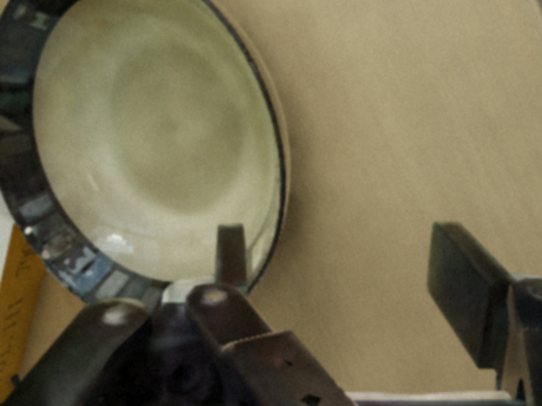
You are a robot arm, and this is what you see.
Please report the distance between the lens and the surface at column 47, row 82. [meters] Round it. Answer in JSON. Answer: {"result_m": 0.35}
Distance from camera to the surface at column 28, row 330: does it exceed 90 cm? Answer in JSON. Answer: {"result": false}
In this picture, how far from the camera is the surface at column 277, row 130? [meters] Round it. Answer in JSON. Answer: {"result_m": 0.25}
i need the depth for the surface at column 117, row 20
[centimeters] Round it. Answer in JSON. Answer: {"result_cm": 33}
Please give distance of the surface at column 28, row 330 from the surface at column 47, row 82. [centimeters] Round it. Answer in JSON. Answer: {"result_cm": 23}
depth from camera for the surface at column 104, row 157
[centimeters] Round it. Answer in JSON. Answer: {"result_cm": 37}
